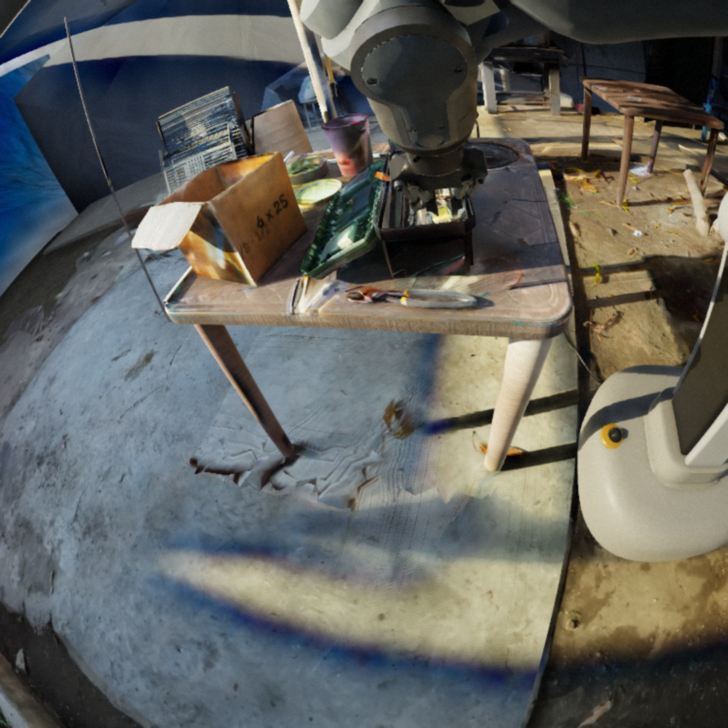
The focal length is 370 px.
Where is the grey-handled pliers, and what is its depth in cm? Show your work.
Position in the image: (378, 295)
Edges: (362, 296), (476, 301)
Span in pixels = √((476 - 362)² + (301 - 296)²) = 114 px
Physical span ≈ 16.9 cm
Distance = focal length · physical span / span in pixels = 370 · 16.9 / 114 = 54.9 cm
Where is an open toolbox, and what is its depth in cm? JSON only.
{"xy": [410, 247], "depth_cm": 51.9}
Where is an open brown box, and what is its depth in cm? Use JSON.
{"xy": [222, 225], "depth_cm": 54.3}
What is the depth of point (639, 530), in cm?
62.9
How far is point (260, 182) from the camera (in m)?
0.575
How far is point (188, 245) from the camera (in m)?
0.646
